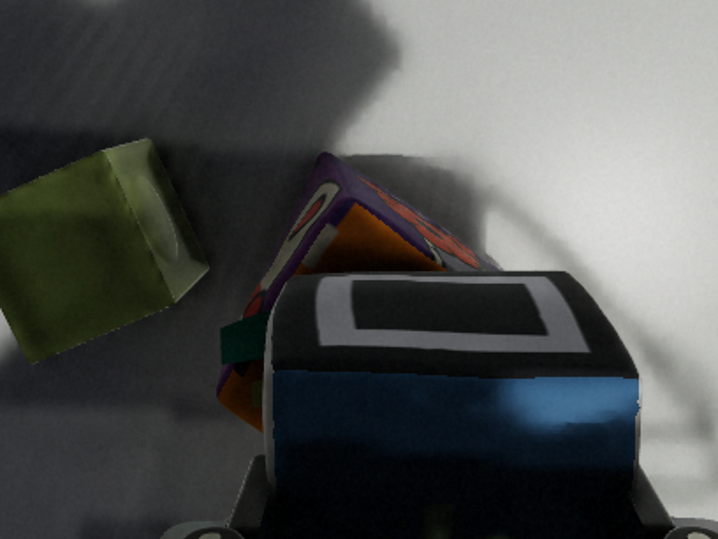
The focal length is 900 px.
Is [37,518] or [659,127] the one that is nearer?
[659,127]

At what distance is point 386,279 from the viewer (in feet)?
0.773

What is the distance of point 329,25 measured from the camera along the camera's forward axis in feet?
1.062

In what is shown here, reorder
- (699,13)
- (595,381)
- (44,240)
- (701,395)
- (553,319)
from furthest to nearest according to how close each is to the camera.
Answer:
1. (701,395)
2. (699,13)
3. (44,240)
4. (553,319)
5. (595,381)

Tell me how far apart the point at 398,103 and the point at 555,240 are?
3.09 inches

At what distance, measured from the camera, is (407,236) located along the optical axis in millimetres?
261

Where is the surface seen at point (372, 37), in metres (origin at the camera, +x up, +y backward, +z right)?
(0.084, -0.324, 0.005)

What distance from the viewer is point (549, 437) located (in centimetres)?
17.8

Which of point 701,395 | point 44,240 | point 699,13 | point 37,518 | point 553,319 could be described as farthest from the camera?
point 37,518

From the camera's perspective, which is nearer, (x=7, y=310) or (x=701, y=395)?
(x=7, y=310)

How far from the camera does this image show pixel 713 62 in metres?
0.319

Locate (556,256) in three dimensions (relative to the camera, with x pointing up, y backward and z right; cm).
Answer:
(0.5, -33.8, 7.5)

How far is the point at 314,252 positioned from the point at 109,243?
0.241 feet

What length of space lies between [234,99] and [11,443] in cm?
16.4

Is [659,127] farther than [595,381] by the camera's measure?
Yes

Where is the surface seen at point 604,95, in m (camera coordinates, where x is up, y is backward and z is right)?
(0.064, -0.324, 0.090)

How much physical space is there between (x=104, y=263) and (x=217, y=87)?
0.264 feet

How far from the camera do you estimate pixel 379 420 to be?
0.180 metres

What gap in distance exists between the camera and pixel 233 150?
336 mm

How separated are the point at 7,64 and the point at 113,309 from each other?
0.106m

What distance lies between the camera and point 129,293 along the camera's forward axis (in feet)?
0.972

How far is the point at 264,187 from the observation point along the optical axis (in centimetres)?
33.8

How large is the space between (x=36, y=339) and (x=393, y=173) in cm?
13.6
